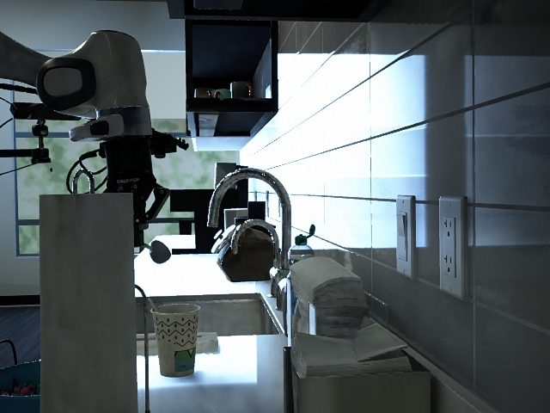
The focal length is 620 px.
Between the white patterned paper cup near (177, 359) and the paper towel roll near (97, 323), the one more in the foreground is the paper towel roll.
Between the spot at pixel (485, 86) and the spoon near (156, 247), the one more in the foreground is the spot at pixel (485, 86).
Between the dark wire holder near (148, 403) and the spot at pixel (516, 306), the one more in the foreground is the spot at pixel (516, 306).
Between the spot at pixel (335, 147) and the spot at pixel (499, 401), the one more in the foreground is the spot at pixel (499, 401).
